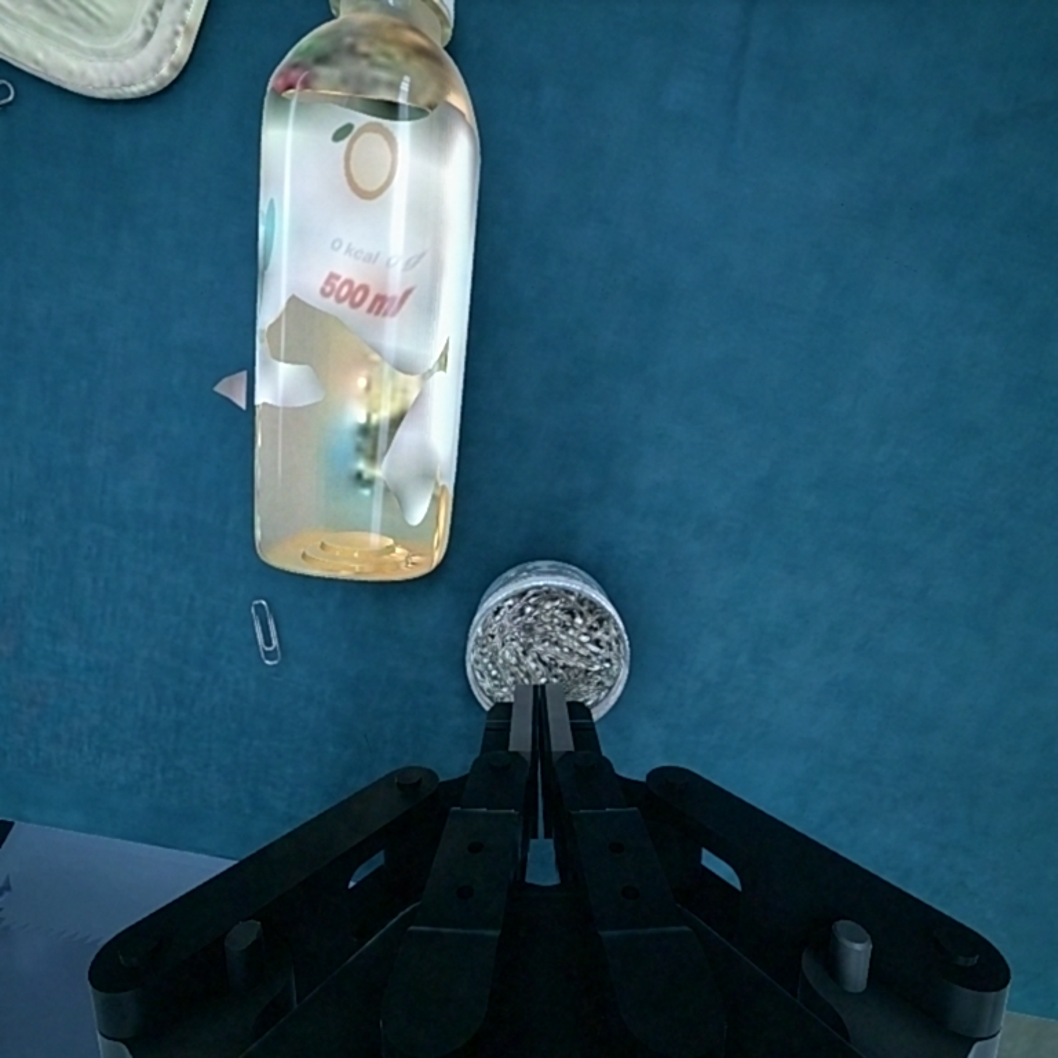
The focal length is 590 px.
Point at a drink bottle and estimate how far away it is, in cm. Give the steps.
Location: (347, 177)
Edges: (257, 286), (469, 291)
Size in the image = √((469 − 257)² + (291 − 286)²) = 212 px
Physical size ≈ 6.1 cm
Distance from the camera = focal length × physical size / size in the image = 590 × 6.1 / 212 = 17.0 cm
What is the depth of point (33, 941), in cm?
37.9
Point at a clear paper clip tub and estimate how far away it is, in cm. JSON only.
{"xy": [529, 576], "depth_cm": 21.7}
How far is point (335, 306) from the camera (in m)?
0.163
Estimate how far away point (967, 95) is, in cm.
20.9
